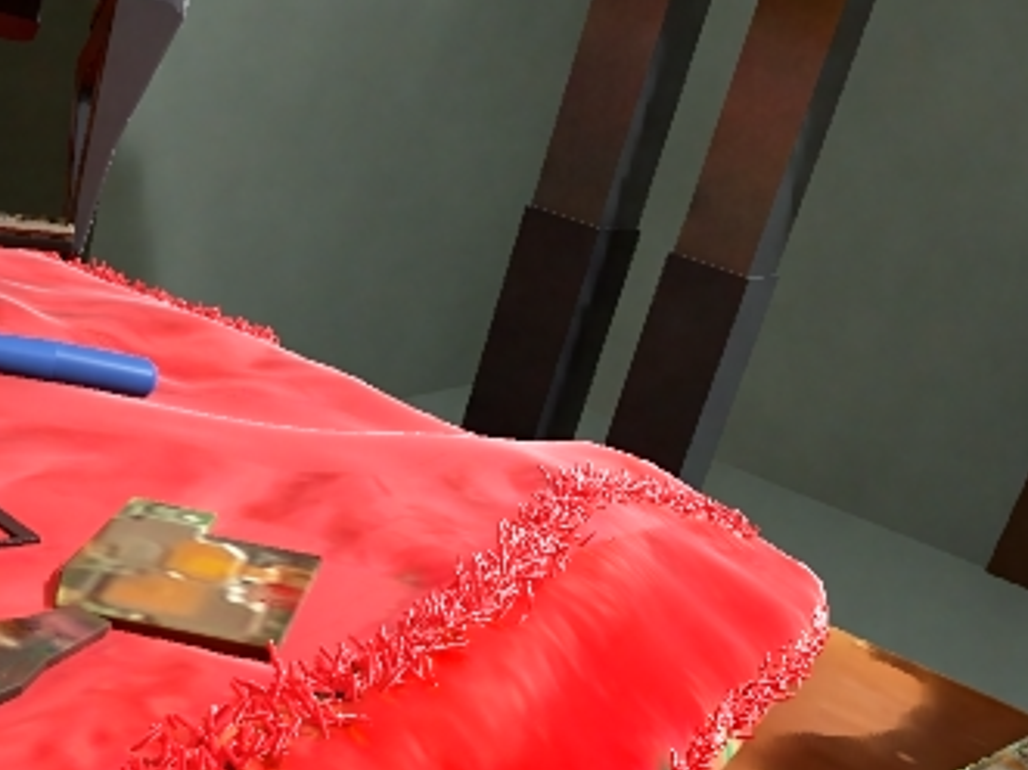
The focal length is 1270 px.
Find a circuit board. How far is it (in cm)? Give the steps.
Position in the image: (184, 585)
Edges: (78, 549), (300, 605)
Apparent span = √((300 − 78)² + (605 − 549)²) = 229 px
True span ≈ 4.1 cm
Depth = focal length × true span / apparent span = 1270 × 4.1 / 229 = 22.7 cm
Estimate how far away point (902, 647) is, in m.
2.033
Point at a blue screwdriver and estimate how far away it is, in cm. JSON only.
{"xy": [51, 358], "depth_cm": 33.2}
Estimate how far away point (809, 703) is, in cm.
32.0
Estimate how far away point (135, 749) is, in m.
0.159
